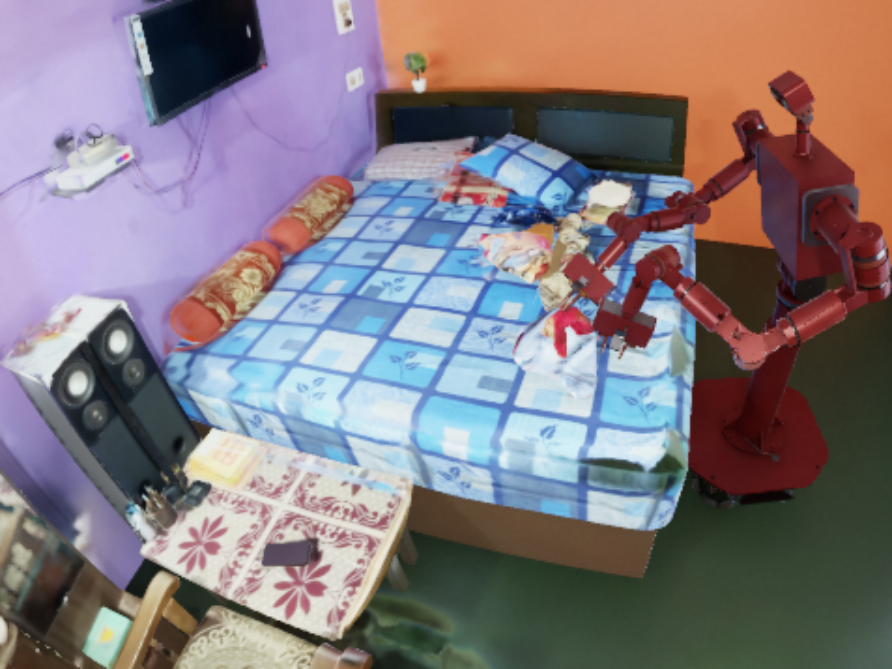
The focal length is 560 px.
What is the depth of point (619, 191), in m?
2.41
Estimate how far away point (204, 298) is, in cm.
195.3
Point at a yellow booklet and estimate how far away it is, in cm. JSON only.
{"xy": [230, 462], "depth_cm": 167.8}
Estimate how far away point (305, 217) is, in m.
2.46
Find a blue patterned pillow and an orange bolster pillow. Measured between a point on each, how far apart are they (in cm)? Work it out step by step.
Blue patterned pillow: at (537, 169), depth ≈ 260.3 cm
Orange bolster pillow: at (199, 326), depth ≈ 188.5 cm
Difference across the image ≈ 148.4 cm
Depth difference = 260.3 - 188.5 = 71.8 cm
Total distance = √(difference across the image² + depth difference²) = √(148.4² + 71.8²) = 164.9 cm
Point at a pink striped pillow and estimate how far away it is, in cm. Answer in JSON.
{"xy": [417, 157], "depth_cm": 288.6}
